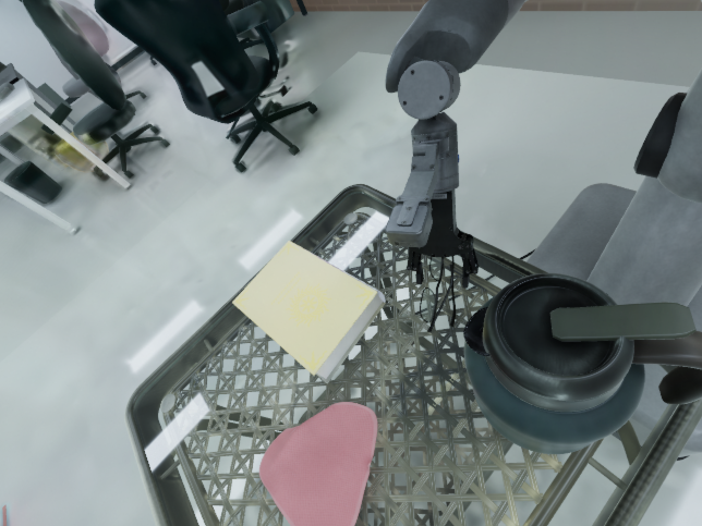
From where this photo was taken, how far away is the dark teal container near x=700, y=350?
8.7 in.
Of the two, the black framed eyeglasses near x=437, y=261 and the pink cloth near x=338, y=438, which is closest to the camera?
The pink cloth.
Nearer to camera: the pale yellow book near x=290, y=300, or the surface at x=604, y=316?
The surface at x=604, y=316.
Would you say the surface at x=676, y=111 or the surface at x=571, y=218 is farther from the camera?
The surface at x=571, y=218.
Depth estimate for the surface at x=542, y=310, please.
10.2 in.
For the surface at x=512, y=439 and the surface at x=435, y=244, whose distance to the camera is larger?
The surface at x=435, y=244.
